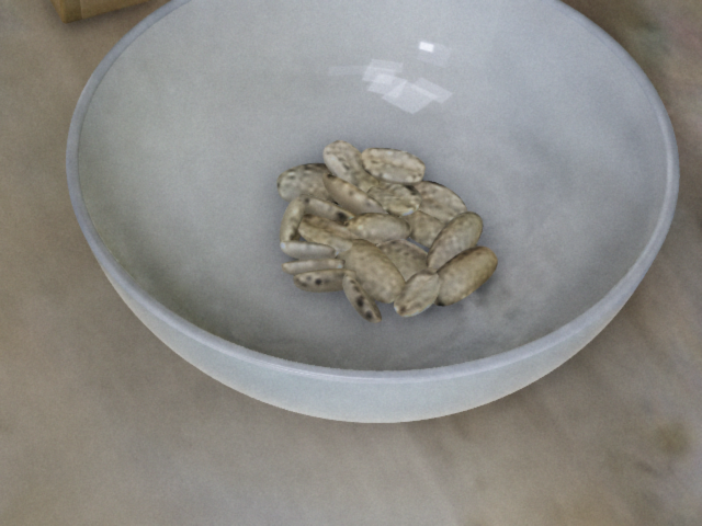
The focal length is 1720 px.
From the look of it, the peanut at pixel (294, 207) is 43.8 centimeters from the camera.
In this image, the depth of the spot at pixel (700, 273) is roughly 44.4 centimeters.
The distance from the spot at pixel (388, 250) to the peanut at pixel (294, 207) is 2.7 centimeters.
The spot at pixel (13, 469) and the spot at pixel (539, 172) sit about 15.2 centimeters from each other.
From the viewpoint, the spot at pixel (533, 64) is farther than the spot at pixel (574, 344) by approximately 7.6 centimeters.
